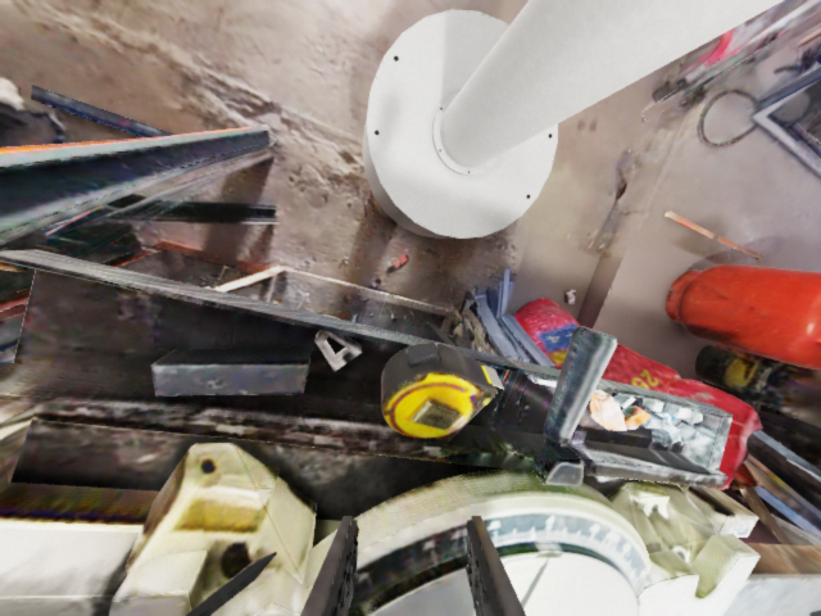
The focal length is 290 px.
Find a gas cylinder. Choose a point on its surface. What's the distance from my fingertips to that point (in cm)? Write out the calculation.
Where the fingertips would meet: at (412, 546), depth ≈ 11.9 cm
Gas cylinder: at (784, 322), depth ≈ 86.0 cm
Ahead = object depth - fingertip depth = 86.0 - 11.9 = 74.1 cm
Right of the fingertips ≈ 112.3 cm
Down from the fingertips ≈ -5.5 cm
Total distance = √(ahead² + right² + down²) = √(74.1² + 112.3² + (-5.5)²) = 134.7 cm
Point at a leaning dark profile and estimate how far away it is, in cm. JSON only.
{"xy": [77, 179], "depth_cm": 33.0}
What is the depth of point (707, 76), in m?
0.934
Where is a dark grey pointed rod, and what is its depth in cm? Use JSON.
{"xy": [217, 603], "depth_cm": 13.7}
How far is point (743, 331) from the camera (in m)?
0.947
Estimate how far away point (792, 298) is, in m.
0.864
